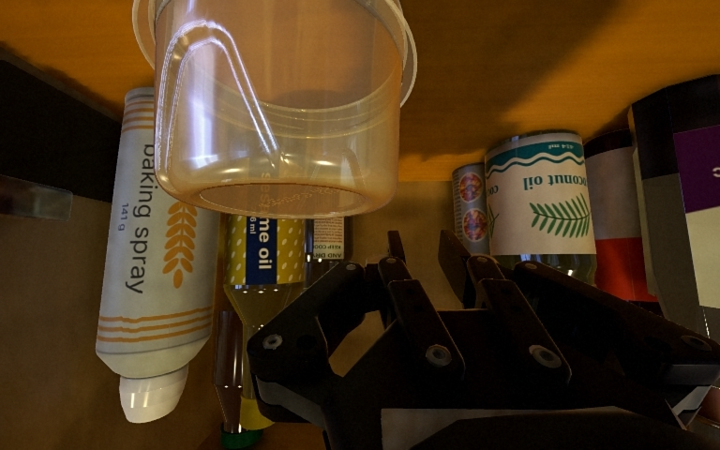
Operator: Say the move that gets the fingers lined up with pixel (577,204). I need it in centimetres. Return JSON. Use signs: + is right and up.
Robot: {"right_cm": 12.5, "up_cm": 1.4}
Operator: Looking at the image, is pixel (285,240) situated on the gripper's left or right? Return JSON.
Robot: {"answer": "left"}
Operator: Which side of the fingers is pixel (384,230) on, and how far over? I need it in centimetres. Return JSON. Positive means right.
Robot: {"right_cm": -0.8}
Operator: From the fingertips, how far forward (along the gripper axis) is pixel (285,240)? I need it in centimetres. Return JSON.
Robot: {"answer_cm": 3.2}
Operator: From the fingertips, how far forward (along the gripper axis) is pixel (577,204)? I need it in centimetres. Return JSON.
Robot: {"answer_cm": 4.5}
